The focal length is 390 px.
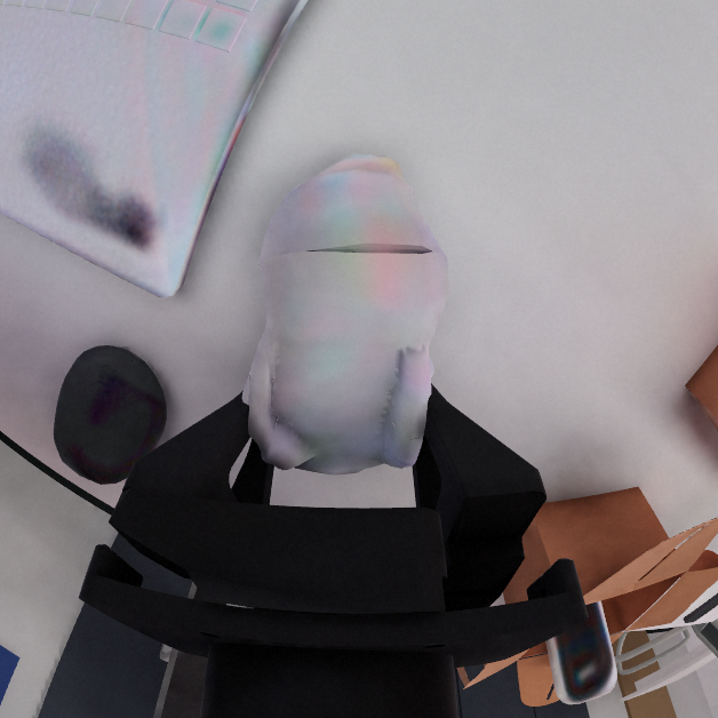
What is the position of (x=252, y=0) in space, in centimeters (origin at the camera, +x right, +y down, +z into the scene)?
(-3.9, -12.7, 9.5)

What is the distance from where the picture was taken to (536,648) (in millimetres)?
219

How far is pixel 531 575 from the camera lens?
22.0 cm

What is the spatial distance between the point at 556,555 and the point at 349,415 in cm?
17.9

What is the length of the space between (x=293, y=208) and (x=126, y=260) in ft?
0.297

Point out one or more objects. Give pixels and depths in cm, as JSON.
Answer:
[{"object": "black computer mouse", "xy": [130, 400], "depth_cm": 17.5}, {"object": "dark rectangular slab", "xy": [702, 609], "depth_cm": 44.5}]

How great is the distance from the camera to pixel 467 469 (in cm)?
8.2

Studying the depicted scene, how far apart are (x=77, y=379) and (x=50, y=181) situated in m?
0.099

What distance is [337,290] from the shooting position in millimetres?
100

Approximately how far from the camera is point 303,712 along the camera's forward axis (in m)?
0.047

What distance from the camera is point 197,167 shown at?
0.128 metres

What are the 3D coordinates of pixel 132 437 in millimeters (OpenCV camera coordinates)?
(-121, 43, 184)

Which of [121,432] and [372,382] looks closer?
[372,382]

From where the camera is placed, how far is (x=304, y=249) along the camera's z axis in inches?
3.97

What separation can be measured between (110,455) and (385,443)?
0.160m

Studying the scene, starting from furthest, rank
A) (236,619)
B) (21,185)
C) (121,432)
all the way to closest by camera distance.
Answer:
(121,432)
(21,185)
(236,619)

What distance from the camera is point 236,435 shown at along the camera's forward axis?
0.102 m

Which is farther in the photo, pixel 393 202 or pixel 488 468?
pixel 393 202
